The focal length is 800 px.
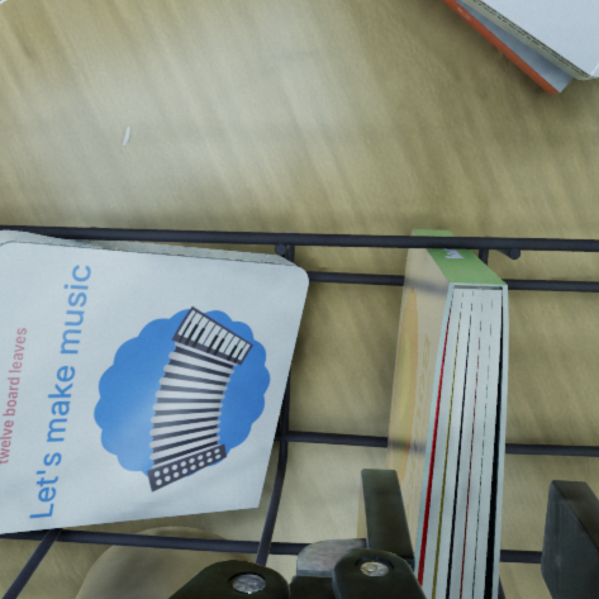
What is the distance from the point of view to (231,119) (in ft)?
0.891

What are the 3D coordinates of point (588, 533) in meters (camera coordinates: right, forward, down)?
(0.050, 0.138, 0.041)

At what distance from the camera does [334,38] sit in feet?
0.867

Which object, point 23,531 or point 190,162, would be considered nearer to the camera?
point 23,531

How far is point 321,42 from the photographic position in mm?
265

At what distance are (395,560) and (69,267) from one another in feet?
0.449

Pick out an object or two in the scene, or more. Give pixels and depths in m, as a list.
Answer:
- white book (136,399): 0.246 m

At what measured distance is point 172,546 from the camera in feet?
0.815

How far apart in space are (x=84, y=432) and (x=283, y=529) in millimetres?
96

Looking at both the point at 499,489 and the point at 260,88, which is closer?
the point at 499,489

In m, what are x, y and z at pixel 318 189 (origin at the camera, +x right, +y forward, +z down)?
(0.007, 0.275, -0.038)

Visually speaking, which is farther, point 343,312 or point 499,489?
point 343,312

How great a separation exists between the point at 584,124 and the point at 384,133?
0.219ft

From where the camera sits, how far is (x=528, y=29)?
232 mm

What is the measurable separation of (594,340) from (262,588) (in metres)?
0.201

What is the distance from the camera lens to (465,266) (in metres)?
0.197

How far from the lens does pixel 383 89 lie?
0.875 feet

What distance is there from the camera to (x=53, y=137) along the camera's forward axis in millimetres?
276
